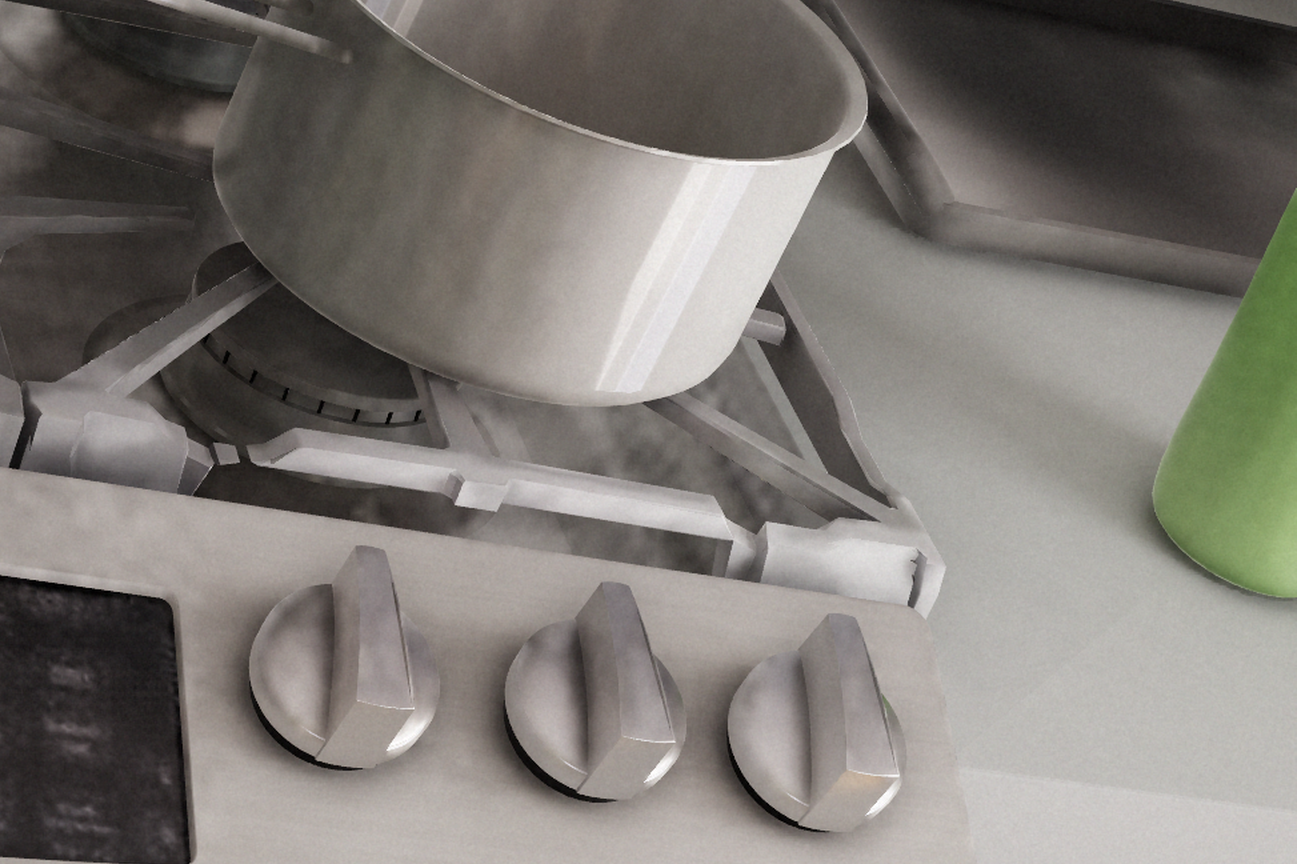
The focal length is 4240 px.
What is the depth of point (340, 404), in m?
1.266
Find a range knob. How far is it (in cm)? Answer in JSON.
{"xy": [357, 642], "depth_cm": 108.1}
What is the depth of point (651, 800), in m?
1.136
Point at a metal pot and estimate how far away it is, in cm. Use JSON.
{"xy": [433, 102], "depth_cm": 117.6}
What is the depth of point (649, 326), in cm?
121.0
